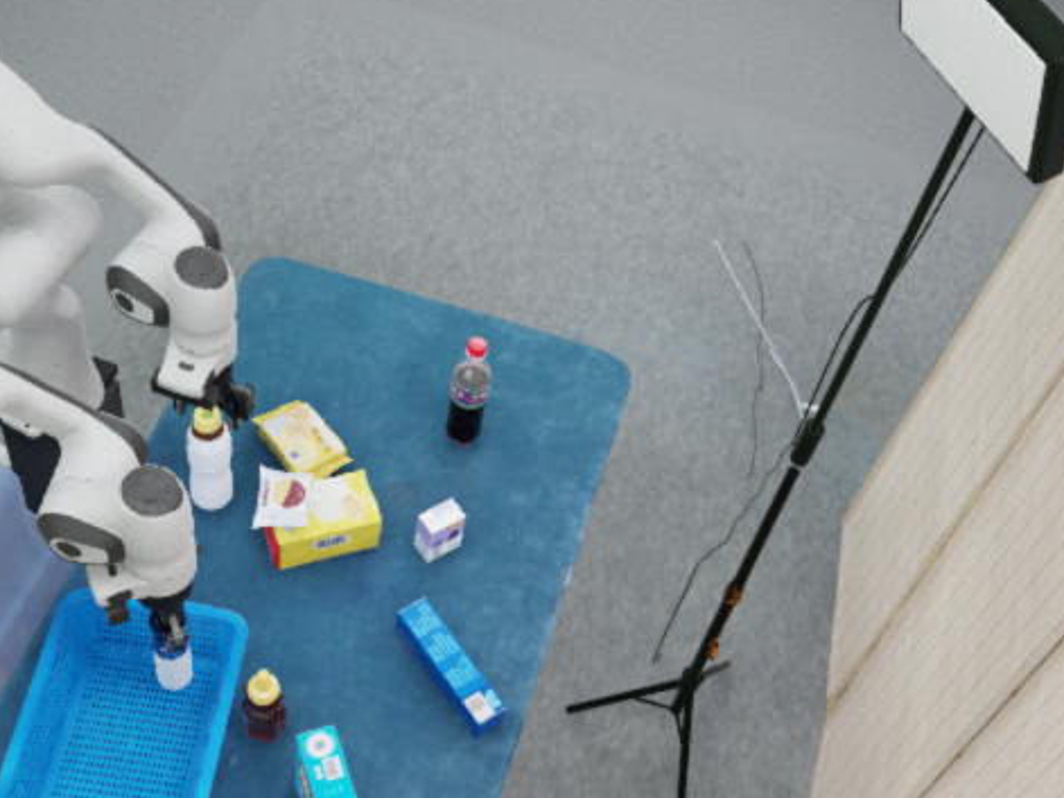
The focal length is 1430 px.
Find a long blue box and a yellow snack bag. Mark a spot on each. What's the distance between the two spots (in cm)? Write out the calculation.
Long blue box: pixel (471, 692), depth ≈ 205.5 cm
Yellow snack bag: pixel (301, 423), depth ≈ 233.9 cm
Difference in the image plane ≈ 46.3 cm
Depth difference = 233.9 - 205.5 = 28.4 cm
Straight-line distance = √(difference in the image plane² + depth difference²) = √(46.3² + 28.4²) = 54.3 cm
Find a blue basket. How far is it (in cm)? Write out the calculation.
Pixel: (197, 794)
Edge pixels: (27, 697), (221, 745)
Apparent size = √((221 - 27)² + (745 - 697)²) = 200 px
Actual size ≈ 26.7 cm
Depth = focal length · actual size / apparent size = 1430 · 26.7 / 200 = 190.9 cm
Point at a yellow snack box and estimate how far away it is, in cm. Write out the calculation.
Pixel: (344, 523)
Edge pixels: (264, 533), (377, 505)
Apparent size = √((377 - 264)² + (533 - 505)²) = 116 px
Actual size ≈ 17.5 cm
Depth = focal length · actual size / apparent size = 1430 · 17.5 / 116 = 215.7 cm
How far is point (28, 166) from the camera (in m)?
1.817
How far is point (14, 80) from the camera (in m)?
1.816
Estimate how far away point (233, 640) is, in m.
2.017
